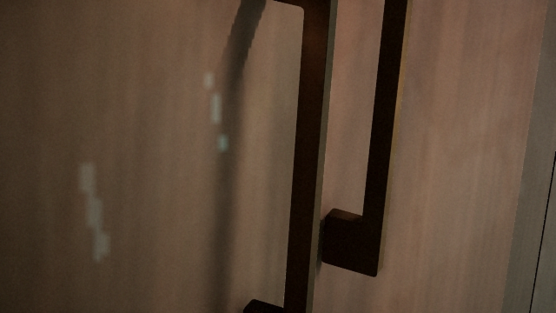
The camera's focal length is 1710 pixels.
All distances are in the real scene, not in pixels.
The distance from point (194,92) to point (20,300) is 13.9 centimetres.
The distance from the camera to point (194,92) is 71.9 centimetres.
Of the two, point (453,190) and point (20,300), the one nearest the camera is point (20,300).
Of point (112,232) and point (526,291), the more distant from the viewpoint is point (526,291).
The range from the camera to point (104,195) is 66.4 centimetres.
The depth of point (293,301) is 81.9 centimetres.
